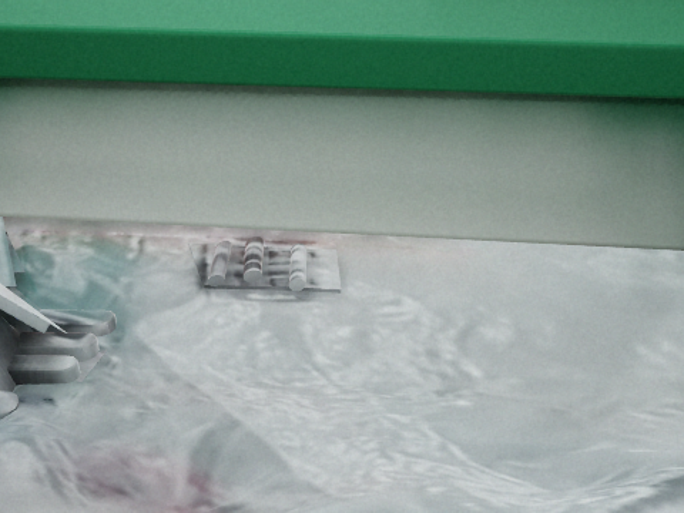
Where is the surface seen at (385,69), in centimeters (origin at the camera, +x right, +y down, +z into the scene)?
(1.1, -4.8, 80.2)

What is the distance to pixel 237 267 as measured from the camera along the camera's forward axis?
1702 millimetres

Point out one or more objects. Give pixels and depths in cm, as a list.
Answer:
- small silver cylinder [299, 254]: 169.7 cm

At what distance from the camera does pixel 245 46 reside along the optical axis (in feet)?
2.633

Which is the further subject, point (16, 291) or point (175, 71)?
point (16, 291)

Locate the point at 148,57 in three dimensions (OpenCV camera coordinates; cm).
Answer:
(-5.0, -5.1, 80.7)

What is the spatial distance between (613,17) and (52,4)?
14.6 centimetres

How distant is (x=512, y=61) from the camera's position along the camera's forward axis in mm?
798

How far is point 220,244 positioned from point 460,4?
0.904 meters

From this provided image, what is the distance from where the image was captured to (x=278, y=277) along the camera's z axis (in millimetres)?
1692

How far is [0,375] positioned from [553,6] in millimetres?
827

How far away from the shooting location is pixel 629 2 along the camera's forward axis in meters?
0.813

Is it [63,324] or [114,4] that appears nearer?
[114,4]

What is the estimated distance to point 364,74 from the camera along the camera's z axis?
0.804 meters

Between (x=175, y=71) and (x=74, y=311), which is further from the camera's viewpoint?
(x=74, y=311)

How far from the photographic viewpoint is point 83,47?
0.807 meters

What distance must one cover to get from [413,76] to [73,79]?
89mm

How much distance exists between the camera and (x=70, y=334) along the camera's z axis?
1635 millimetres
